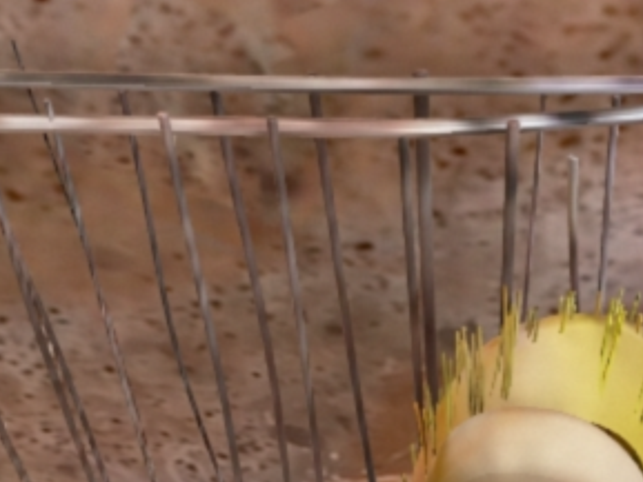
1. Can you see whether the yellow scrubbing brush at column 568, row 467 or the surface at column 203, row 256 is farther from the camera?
the surface at column 203, row 256
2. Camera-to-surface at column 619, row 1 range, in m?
0.205 metres
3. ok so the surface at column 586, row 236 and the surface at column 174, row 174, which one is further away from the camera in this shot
the surface at column 586, row 236
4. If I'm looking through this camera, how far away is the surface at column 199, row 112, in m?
0.247 metres
